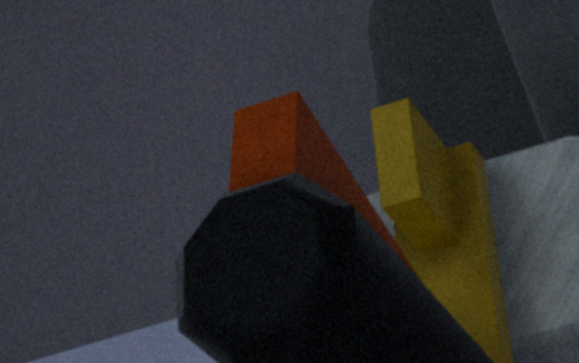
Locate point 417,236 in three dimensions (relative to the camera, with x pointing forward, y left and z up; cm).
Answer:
(35.2, -2.4, -1.0)

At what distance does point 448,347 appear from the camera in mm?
290

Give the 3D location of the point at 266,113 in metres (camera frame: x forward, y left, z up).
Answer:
(0.284, 0.003, 0.010)

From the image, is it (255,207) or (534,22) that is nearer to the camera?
(255,207)

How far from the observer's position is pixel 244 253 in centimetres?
26.2

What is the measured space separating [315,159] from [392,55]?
1.056 meters

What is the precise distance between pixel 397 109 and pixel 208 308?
10.0cm

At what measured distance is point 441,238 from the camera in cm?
35.3

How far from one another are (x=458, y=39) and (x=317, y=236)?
1.066m

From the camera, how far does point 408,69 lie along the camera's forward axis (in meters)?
1.319

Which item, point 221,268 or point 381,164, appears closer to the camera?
point 221,268

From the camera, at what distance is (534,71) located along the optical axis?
1.005 metres

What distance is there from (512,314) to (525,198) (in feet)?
0.082

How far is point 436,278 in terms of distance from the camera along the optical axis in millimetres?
354

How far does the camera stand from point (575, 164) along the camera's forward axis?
14.38 inches

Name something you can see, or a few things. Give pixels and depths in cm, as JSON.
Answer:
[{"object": "handle", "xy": [275, 269], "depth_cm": 25.9}]

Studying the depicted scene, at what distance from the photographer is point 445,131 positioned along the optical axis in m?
1.281

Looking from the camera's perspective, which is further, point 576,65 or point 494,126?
point 494,126
